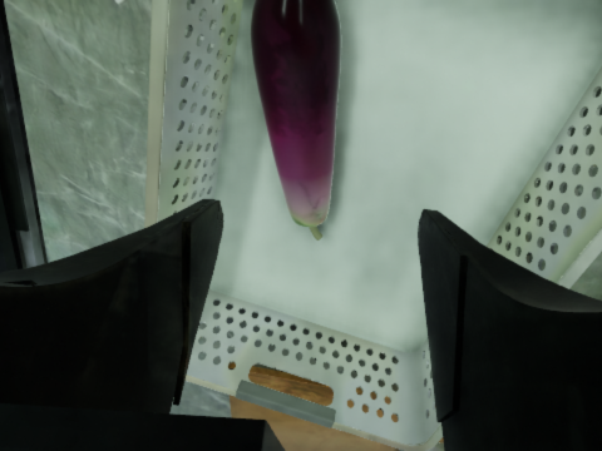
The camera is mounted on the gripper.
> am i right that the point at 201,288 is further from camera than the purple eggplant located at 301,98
No
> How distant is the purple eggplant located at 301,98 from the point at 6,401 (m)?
About 0.189 m
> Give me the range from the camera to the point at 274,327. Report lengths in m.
About 0.358 m
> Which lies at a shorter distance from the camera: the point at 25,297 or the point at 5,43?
The point at 25,297
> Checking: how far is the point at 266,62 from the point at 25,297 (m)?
About 0.179 m
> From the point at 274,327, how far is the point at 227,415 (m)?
About 0.188 m
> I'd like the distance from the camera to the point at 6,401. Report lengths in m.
About 0.065 m
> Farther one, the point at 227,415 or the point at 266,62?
The point at 227,415
